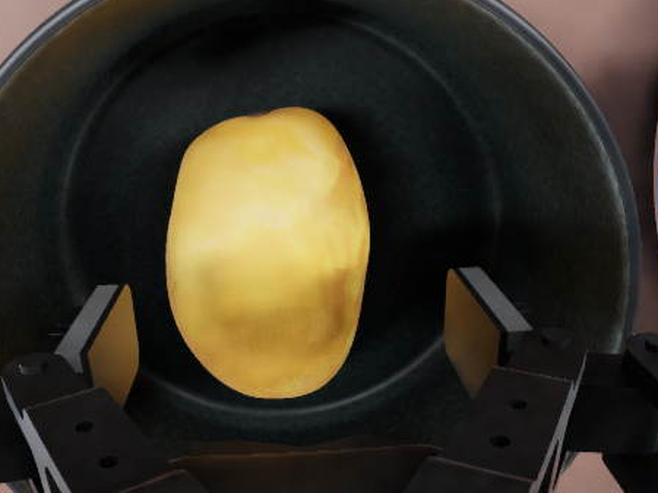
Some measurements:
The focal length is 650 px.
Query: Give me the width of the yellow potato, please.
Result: 58 mm
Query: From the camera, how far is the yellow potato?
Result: 172 mm
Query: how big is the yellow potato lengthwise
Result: 85 mm
